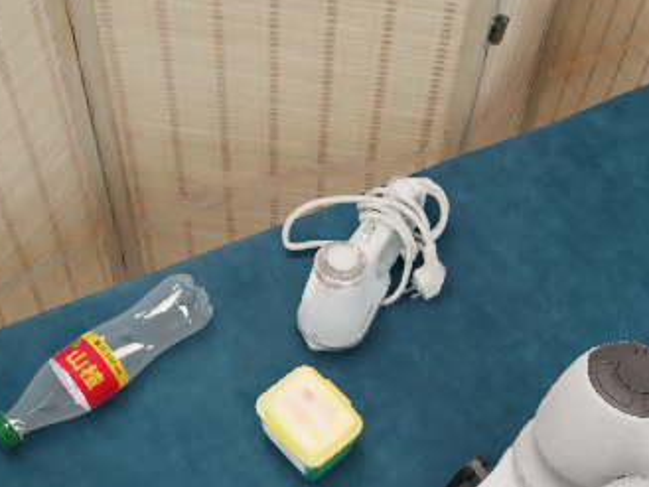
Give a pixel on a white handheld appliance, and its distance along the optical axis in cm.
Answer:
(350,318), 106.8 cm

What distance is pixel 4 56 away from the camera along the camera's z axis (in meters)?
1.228

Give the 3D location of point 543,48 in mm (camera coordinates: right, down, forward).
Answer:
(382, -340, 1879)

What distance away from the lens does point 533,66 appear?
1.877 metres

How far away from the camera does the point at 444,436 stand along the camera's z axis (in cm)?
106.7

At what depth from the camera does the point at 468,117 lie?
52.81 inches

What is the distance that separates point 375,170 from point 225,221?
271mm

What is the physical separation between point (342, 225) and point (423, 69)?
0.229 metres

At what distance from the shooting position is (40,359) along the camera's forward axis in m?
1.093

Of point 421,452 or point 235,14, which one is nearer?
point 421,452

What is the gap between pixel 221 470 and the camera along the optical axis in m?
1.039

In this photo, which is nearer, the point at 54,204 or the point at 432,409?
the point at 432,409

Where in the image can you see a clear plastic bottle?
(121,355)

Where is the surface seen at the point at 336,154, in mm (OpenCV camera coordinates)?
(17, -117, 1446)

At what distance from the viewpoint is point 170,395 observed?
1079 mm

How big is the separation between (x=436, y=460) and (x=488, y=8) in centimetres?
49.7

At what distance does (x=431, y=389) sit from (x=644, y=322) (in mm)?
254

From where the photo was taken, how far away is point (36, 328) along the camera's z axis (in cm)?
111.2

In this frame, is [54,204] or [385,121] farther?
[54,204]
